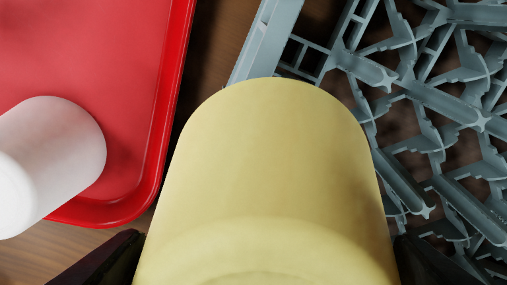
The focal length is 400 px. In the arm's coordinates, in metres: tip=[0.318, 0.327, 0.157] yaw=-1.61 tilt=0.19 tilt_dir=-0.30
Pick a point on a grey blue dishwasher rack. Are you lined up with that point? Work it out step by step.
Grey blue dishwasher rack: at (402, 192)
Spot straight below the gripper: (256, 90)
Error right in the picture ≈ 0.084 m
Error up in the picture ≈ -0.044 m
Picture right, in the arm's axes = (cos(yaw), sin(yaw)) = (cos(-1.61), sin(-1.61)) = (-0.039, -0.999)
Picture up, in the arm's axes = (-sin(yaw), cos(yaw)) = (0.999, -0.039)
Move = error right · picture right + error up · picture up = 0.084 · (-0.039, -0.999) + (-0.044) · (0.999, -0.039) = (-0.047, -0.082) m
New position = tip + move = (0.318, 0.327) + (-0.047, -0.082) = (0.271, 0.245) m
Distance to move = √((-0.047)² + (-0.082)²) = 0.095 m
Lined up (within 0.02 m)? 0.095 ≥ 0.02, so no
